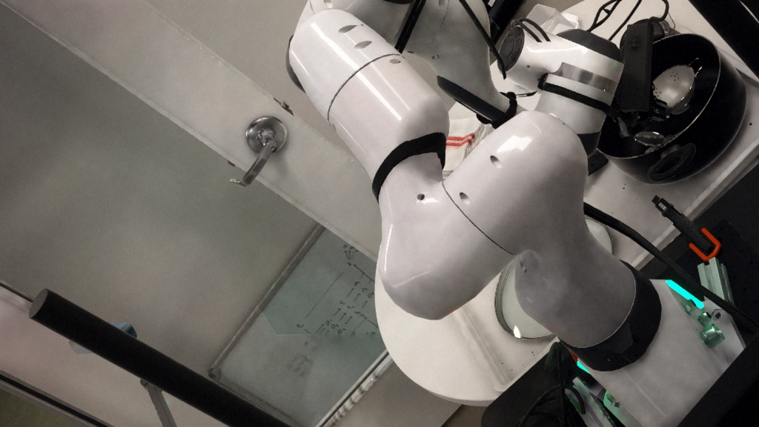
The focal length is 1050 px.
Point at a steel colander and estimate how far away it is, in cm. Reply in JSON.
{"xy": [668, 88], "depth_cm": 175.9}
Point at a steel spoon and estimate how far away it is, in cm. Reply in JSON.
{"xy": [644, 136], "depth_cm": 177.2}
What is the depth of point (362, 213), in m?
2.52
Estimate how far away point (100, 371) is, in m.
2.53
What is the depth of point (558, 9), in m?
2.85
